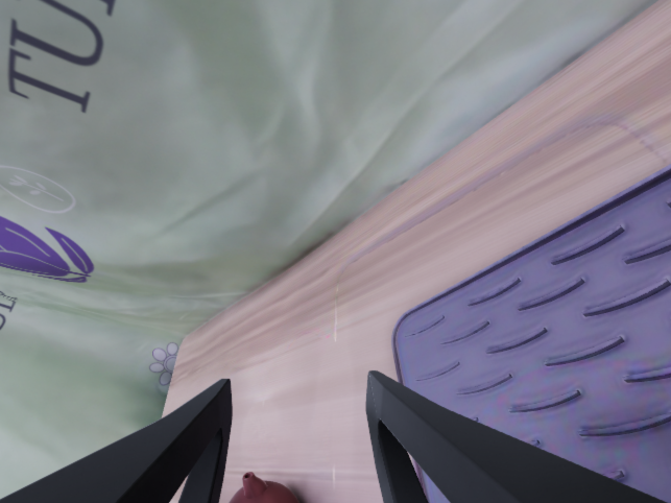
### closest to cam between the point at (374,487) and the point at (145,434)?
The point at (145,434)

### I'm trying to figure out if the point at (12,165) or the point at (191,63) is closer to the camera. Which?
The point at (191,63)

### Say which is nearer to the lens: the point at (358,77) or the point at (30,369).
The point at (358,77)

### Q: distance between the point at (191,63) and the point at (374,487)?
31.5 cm

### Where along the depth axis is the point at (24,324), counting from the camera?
55.6 cm

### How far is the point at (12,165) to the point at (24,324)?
44.9 cm

